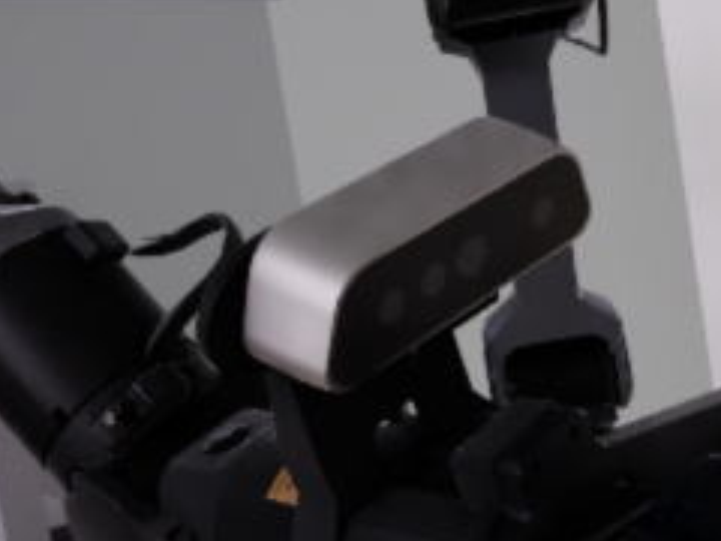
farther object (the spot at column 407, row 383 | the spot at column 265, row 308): spot at column 407, row 383
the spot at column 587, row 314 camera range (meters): 0.719
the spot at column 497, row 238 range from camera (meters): 0.203
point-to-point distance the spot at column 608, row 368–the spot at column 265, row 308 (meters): 0.568
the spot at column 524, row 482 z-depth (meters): 0.187
